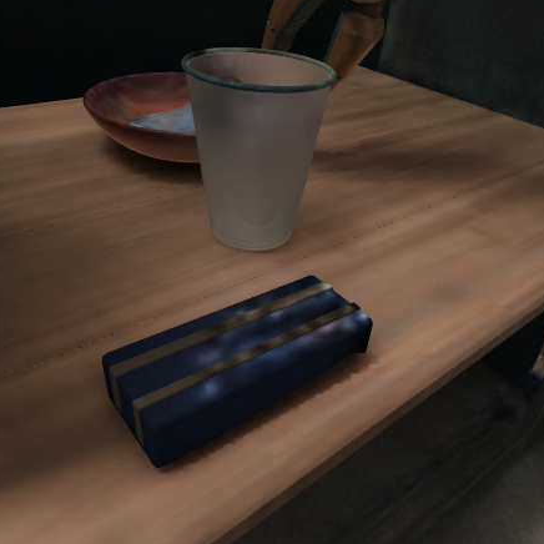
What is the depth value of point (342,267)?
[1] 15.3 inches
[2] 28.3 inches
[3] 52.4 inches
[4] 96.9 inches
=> [1] 15.3 inches
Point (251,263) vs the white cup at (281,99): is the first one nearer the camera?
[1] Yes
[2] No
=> [2] No
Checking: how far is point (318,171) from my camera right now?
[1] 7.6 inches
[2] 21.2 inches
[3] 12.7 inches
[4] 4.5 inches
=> [2] 21.2 inches
